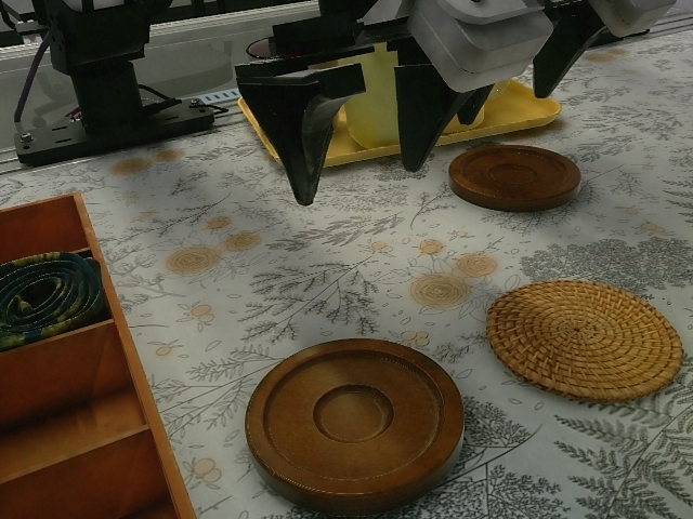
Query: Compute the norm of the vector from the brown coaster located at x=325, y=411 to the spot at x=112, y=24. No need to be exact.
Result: Around 44 cm
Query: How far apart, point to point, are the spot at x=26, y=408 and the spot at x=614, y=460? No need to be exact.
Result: Around 30 cm
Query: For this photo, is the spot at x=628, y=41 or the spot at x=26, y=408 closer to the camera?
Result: The spot at x=26, y=408
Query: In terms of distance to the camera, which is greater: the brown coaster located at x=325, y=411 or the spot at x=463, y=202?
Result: The spot at x=463, y=202
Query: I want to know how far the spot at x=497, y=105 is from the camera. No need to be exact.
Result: Around 71 cm
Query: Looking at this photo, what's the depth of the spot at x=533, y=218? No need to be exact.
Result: Around 51 cm
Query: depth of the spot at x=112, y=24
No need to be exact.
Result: Around 60 cm
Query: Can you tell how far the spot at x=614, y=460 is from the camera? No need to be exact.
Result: Around 31 cm
